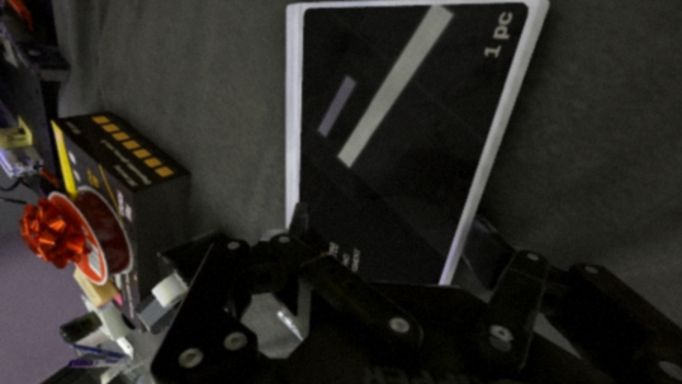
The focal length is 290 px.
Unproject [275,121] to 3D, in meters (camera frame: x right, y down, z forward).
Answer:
(-0.048, -0.047, 0.208)

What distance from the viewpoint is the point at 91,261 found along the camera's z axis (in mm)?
265

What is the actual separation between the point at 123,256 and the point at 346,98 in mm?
269

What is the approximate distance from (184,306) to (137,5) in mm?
278

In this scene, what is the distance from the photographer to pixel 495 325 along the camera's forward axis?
7.5 centimetres

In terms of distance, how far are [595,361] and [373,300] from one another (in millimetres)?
84

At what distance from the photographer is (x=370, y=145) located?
161 millimetres

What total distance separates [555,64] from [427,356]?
0.424 ft

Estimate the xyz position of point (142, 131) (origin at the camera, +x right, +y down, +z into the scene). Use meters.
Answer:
(-0.210, -0.060, 0.298)

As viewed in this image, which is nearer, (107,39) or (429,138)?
(429,138)

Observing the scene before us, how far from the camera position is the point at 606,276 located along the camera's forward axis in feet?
0.355

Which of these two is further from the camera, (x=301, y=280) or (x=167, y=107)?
(x=167, y=107)

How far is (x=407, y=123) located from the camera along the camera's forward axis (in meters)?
0.148

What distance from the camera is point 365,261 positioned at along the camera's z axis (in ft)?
0.605

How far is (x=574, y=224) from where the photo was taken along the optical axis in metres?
0.143

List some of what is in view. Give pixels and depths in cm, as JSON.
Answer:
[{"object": "black box", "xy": [122, 181], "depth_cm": 24.1}, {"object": "red bow", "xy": [38, 221], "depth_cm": 23.6}]

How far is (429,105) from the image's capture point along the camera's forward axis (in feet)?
0.464

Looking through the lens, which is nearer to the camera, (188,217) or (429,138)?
(429,138)
